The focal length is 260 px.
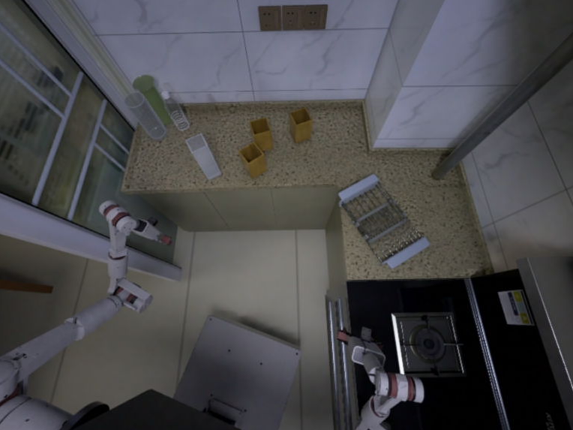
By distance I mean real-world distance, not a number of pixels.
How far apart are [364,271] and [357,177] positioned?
1.490 feet

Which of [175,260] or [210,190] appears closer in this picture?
[210,190]

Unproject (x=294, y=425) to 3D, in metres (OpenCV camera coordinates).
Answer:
(0.047, 1.296, 1.601)

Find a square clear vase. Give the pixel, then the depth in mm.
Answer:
(202, 154), 1095 mm

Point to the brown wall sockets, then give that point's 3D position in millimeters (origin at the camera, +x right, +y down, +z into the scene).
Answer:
[273,18], at (-52, -760, 1007)

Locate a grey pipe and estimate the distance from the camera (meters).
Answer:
(529, 83), 0.750 meters

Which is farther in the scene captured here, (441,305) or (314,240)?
(314,240)

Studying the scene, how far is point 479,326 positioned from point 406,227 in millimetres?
467

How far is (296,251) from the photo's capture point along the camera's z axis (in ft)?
6.53

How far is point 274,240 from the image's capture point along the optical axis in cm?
202.3

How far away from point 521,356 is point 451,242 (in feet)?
1.51

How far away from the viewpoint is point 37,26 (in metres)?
0.89

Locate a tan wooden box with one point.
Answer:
(247,157)

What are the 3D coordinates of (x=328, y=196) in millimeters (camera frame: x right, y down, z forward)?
(233, -99, 1438)

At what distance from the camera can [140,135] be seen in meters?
1.38

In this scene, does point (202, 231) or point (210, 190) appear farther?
point (202, 231)

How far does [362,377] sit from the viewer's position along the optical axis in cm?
97.0

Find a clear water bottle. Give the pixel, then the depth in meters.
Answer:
[171,106], 1.236 meters

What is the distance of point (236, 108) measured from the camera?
143.5cm

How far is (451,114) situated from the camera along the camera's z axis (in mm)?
1073

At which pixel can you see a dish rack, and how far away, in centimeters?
[370, 182], 117.0 centimeters

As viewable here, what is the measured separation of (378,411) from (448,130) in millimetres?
1128

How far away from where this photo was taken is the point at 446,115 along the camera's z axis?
1077mm
